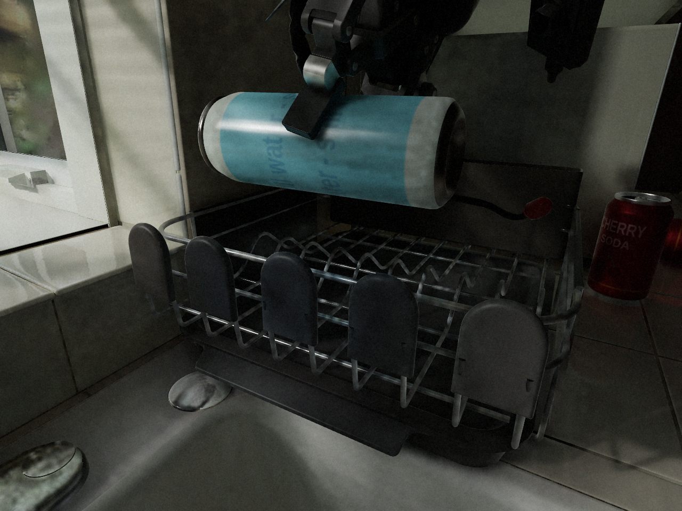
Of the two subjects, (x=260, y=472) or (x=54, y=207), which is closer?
(x=260, y=472)

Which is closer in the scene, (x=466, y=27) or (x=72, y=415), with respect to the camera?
(x=72, y=415)

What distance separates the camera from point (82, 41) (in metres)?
0.380

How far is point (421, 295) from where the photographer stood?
0.224 metres

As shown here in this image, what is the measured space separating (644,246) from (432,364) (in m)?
0.313

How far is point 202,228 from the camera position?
384 millimetres

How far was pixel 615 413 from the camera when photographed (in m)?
0.314

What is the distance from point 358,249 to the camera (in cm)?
58.7

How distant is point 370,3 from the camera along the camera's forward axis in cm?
23.3

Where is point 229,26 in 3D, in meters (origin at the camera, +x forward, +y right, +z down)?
(0.384, -0.104, -0.215)

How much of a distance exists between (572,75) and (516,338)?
489mm

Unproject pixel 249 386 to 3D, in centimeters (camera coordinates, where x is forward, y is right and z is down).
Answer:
(30.1, -6.7, 9.6)

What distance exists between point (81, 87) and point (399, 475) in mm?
439

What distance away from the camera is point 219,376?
312mm

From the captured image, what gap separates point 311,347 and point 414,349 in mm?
68

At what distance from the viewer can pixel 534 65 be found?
0.547 m

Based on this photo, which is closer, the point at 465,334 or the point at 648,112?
the point at 465,334
